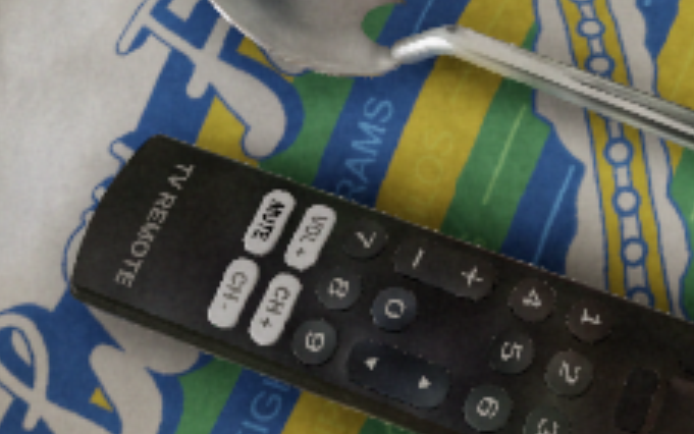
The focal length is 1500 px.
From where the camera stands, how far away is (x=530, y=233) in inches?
11.47

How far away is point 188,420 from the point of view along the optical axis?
0.29m

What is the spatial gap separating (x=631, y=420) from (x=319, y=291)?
2.40 inches

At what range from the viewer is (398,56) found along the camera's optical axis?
0.30m

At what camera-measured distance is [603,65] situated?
0.30 m

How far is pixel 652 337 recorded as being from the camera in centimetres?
26.7

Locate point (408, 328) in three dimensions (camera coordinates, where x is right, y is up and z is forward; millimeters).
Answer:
(11, -20, 272)

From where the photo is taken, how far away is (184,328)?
0.914ft

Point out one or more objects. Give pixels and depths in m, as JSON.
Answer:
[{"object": "black remote", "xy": [628, 401], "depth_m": 0.261}]

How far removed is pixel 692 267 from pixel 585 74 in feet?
0.14

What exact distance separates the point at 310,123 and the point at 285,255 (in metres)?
0.03

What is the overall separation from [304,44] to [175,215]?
4.4 cm

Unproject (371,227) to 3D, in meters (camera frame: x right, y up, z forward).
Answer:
(0.005, -0.002, 0.281)

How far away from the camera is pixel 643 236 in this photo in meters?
0.29

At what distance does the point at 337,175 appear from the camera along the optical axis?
0.30 metres
